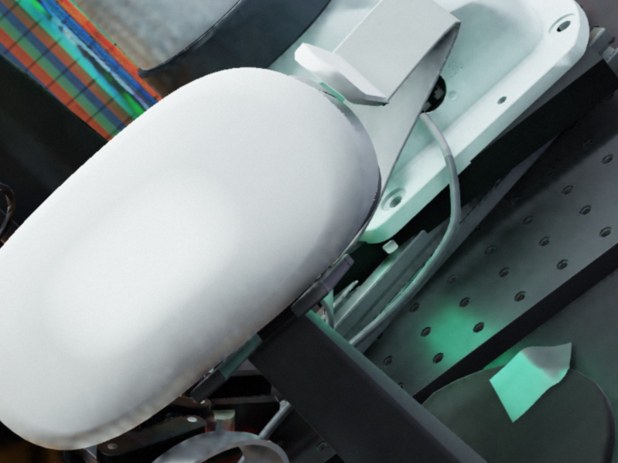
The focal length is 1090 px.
how far away is the point at (157, 112) from the camera in this shot
Measure in centimetres.
38.1

Tell me the distance from the viewpoint to the point at (120, 453). Measure in centimetres.
52.3

What is the depth value of the point at (585, 32)? Measure in centimetres.
59.0

I'd like the distance from the camera to the point at (284, 363). Measure in centimetres.
45.9

Which is farther out, the point at (90, 342) or the point at (562, 316)?
point at (562, 316)

Tell me the distance from the camera to the point at (18, 178). Measure in centimetres.
124.8

What is the distance between the point at (585, 32) and the point at (120, 453), measured point to point? Measure in centimetres.
32.6

